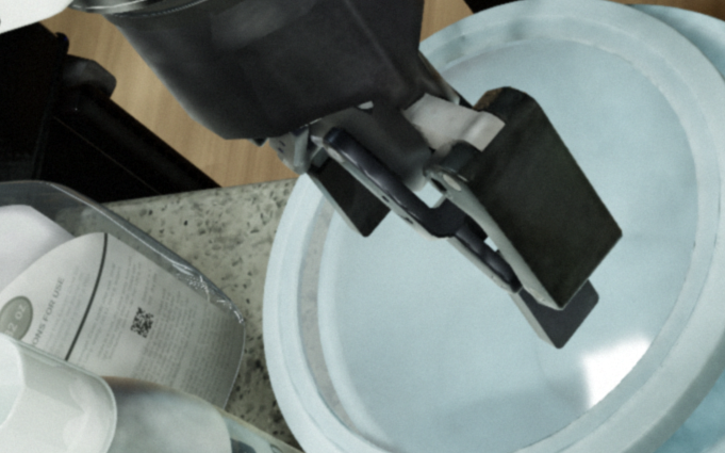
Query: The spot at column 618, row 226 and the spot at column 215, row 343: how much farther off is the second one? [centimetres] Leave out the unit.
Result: 21
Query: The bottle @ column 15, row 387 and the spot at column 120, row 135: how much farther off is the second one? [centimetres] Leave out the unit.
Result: 40
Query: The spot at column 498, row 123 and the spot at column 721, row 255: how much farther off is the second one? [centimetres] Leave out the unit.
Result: 6
